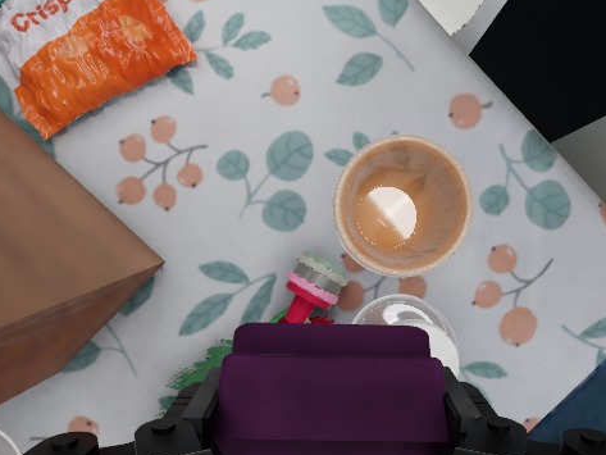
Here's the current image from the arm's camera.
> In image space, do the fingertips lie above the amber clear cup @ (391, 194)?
no
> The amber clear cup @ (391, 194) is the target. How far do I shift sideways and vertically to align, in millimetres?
43 millimeters right, then 57 millimeters up
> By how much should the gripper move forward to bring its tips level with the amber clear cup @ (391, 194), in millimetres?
203 millimeters
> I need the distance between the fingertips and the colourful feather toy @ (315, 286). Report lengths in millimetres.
174 millimeters
